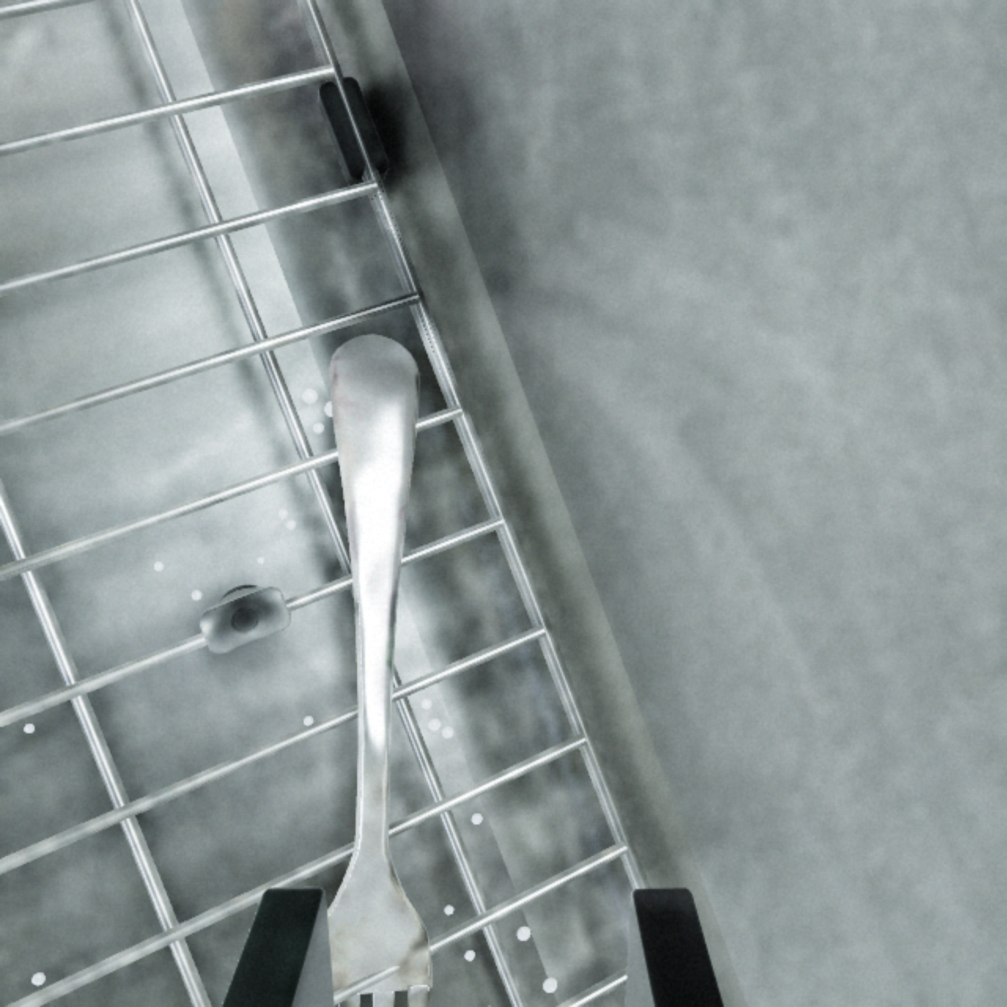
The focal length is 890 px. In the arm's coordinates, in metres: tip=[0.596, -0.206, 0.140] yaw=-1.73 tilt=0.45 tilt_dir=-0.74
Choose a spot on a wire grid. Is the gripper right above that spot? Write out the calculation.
Wire grid: at (356, 156)
Going straight down, the gripper lands at: (375, 745)
Error right in the image ≈ -0.008 m
Error up in the image ≈ 0.137 m
Image right, in the arm's axes = (cos(yaw), sin(yaw)) = (cos(-1.73), sin(-1.73)) = (-0.159, -0.987)
Image up, in the arm's axes = (-sin(yaw), cos(yaw)) = (0.987, -0.159)
Move = error right * image right + error up * image up = -0.008 * (-0.159, -0.987) + 0.137 * (0.987, -0.159) = (0.136, -0.014) m
Goal = tip + move = (0.596, -0.206) + (0.136, -0.014) = (0.732, -0.220) m
Length of the move = sqrt(0.136^2 + (-0.014)^2) = 0.137 m
Lined up (within 0.02 m)? 0.137 >= 0.02, so no
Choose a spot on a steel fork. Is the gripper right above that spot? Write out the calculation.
Steel fork: at (384, 930)
Going straight down, the gripper lands at: (375, 745)
Error right in the image ≈ -0.002 m
Error up in the image ≈ -0.032 m
Image right, in the arm's axes = (cos(yaw), sin(yaw)) = (cos(-1.73), sin(-1.73)) = (-0.159, -0.987)
Image up, in the arm's axes = (-sin(yaw), cos(yaw)) = (0.987, -0.159)
Move = error right * image right + error up * image up = -0.002 * (-0.159, -0.987) + (-0.032) * (0.987, -0.159) = (-0.031, 0.007) m
Goal = tip + move = (0.596, -0.206) + (-0.031, 0.007) = (0.565, -0.199) m
Length of the move = sqrt((-0.031)^2 + 0.007^2) = 0.032 m
Lined up (within 0.02 m)? 0.032 >= 0.02, so no
